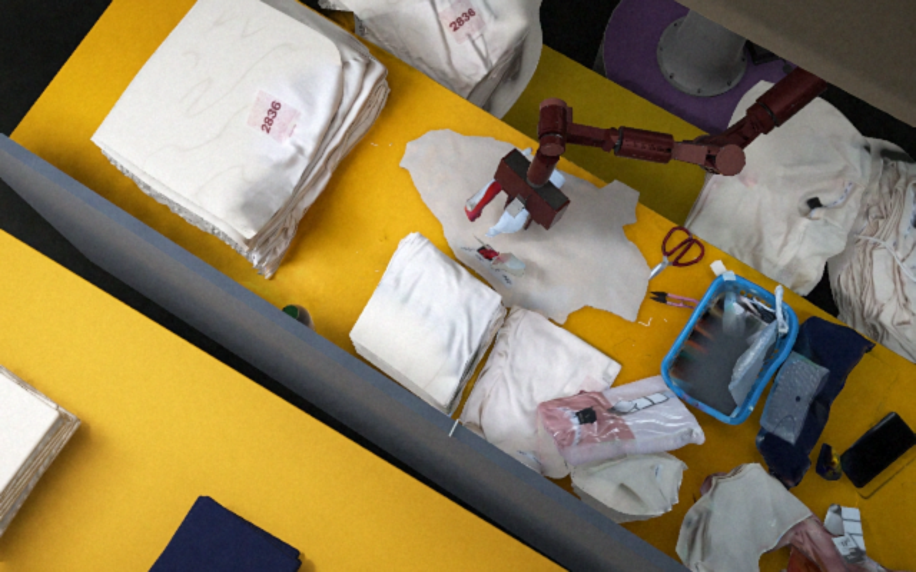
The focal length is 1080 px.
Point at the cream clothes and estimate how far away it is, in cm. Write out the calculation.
Pixel: (709, 532)
Opposite edges: (702, 496), (762, 551)
Span in pixels = √((762 − 702)² + (551 − 496)²) = 81 px
Real span ≈ 15.9 cm
Depth = focal length × real span / span in pixels = 1080 × 15.9 / 81 = 212.0 cm
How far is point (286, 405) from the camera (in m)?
2.306
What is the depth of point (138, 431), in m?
2.284
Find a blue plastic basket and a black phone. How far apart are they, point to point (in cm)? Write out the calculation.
Blue plastic basket: pixel (789, 339), depth ≈ 227.3 cm
Black phone: pixel (889, 432), depth ≈ 231.3 cm
Offset in the image plane ≈ 30.3 cm
Depth offset = 231.3 − 227.3 = 4.0 cm
Distance = √(offset in the image plane² + depth offset²) = √(30.3² + 4.0²) = 30.6 cm
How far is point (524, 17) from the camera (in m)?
2.591
